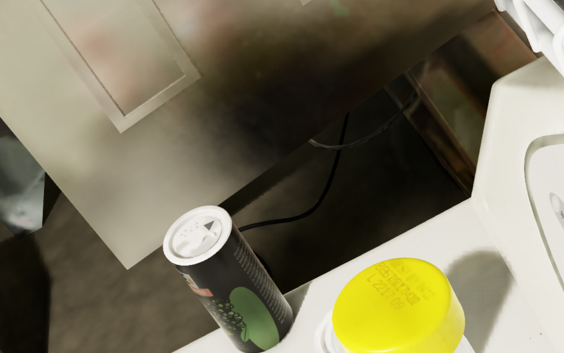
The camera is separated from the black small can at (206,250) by 64 centimeters.
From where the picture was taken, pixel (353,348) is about 35 centimeters away.
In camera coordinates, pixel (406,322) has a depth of 35 centimeters.
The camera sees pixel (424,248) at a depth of 69 centimeters.
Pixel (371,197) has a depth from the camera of 204 centimeters.
